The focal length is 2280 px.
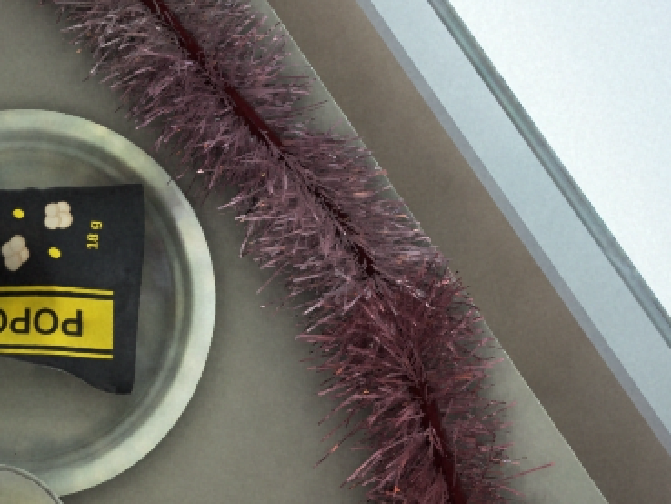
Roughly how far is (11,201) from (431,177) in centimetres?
43.0

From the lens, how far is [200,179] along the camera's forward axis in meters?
1.296

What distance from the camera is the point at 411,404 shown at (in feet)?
4.028

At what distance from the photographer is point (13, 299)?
1.236m

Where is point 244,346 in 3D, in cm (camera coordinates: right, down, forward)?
(-5.1, 5.3, 127.7)

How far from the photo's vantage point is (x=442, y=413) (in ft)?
4.089

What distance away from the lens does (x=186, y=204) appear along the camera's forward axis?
1.275m

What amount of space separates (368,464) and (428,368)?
6.7 cm

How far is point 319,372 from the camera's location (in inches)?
49.05

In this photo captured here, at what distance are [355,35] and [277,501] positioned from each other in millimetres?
466

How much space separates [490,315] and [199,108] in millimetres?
381

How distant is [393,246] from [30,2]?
0.856 feet

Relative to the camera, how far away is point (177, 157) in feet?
4.262

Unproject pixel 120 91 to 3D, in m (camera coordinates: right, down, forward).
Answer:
(-0.124, -0.092, 1.308)

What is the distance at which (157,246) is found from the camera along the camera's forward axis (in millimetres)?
1285

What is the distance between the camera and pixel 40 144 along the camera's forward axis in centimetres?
129.0

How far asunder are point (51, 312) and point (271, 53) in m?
0.202

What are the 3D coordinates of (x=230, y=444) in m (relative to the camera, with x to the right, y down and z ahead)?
(-0.059, 0.107, 1.266)
